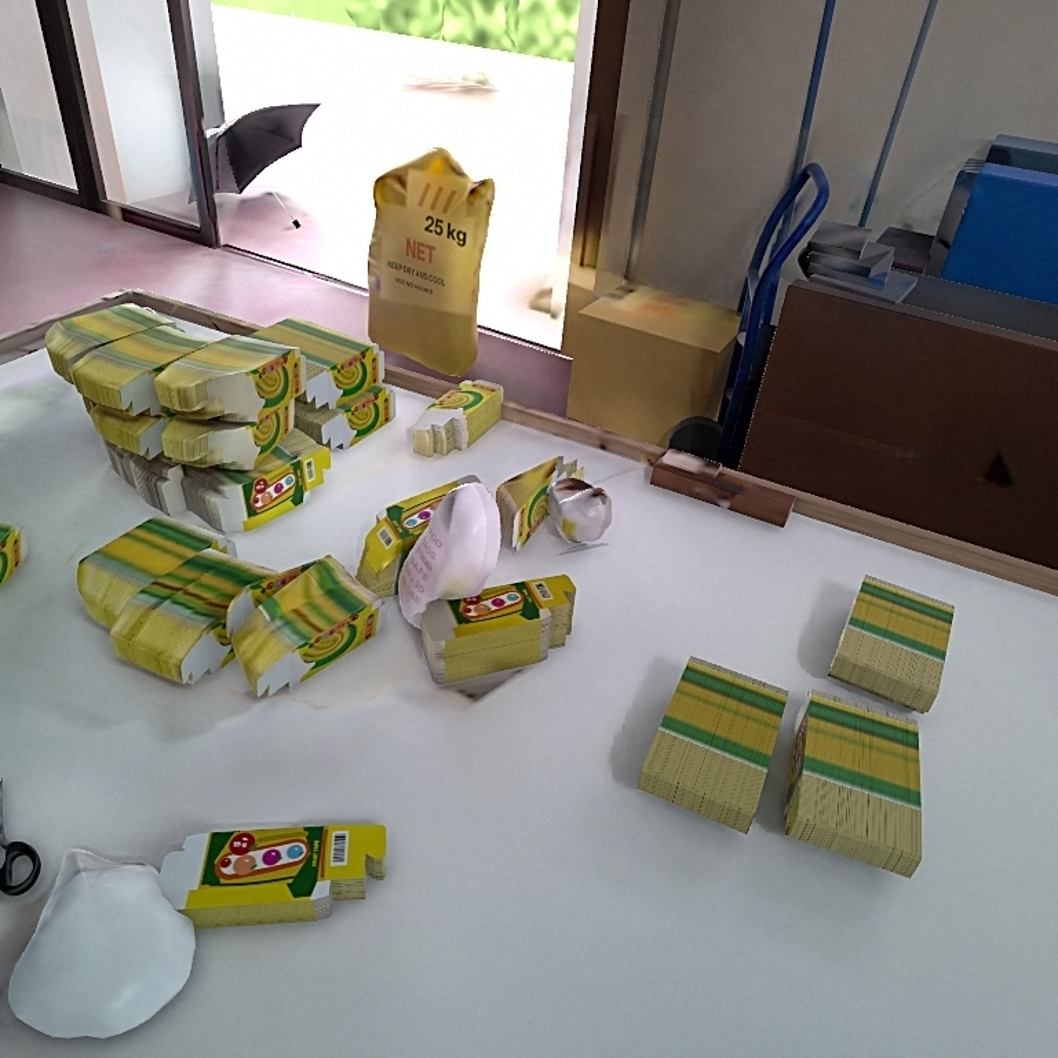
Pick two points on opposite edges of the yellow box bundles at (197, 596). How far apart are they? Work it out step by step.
True size ~ 16.8 cm
Opposite edges: (133, 663), (234, 558)
Size in pixels = sqrt((234 - 133)**2 + (663 - 558)**2) = 146 px
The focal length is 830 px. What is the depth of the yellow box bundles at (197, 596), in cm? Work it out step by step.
Depth = focal length * true size / size in pixels = 830 * 16.8 / 146 = 95.5 cm
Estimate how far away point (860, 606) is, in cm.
101.4
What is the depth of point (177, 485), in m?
1.16
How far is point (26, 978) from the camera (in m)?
0.63
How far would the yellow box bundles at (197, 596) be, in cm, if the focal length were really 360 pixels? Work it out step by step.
Depth = focal length * true size / size in pixels = 360 * 16.8 / 146 = 41.4 cm
